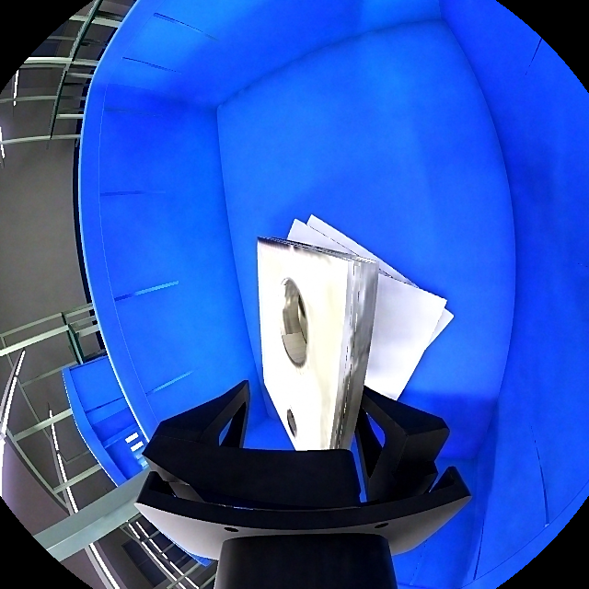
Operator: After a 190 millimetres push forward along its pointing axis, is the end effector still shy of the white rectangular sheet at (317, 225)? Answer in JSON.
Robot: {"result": false}
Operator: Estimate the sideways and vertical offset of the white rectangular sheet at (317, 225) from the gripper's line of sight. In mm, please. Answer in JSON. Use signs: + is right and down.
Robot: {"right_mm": 17, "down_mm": -97}
